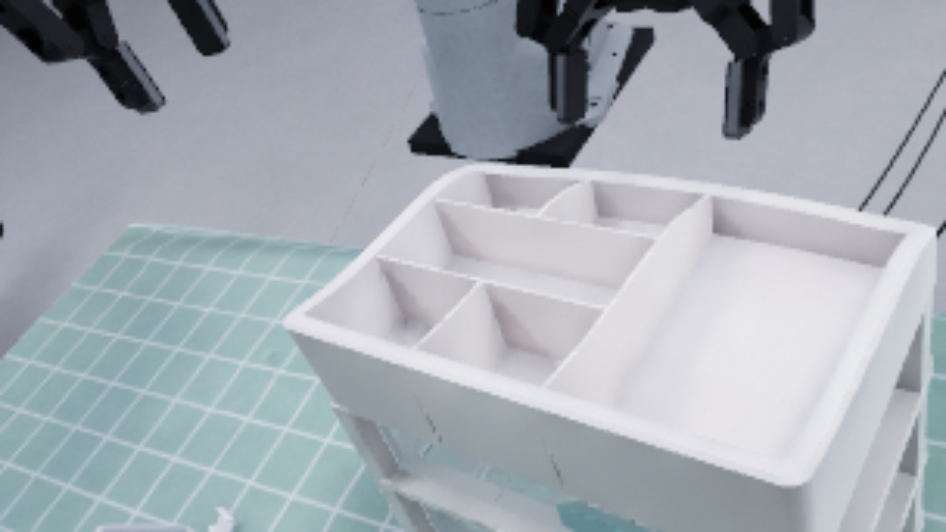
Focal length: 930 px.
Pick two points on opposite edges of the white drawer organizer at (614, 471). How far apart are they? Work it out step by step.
Real span: about 30.4 cm
Opposite edges: (289, 311), (923, 522)
Span in pixels = sqrt((923 - 289)^2 + (522 - 311)^2) = 668 px
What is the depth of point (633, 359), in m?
0.379
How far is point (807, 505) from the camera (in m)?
0.273
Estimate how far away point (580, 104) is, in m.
0.510
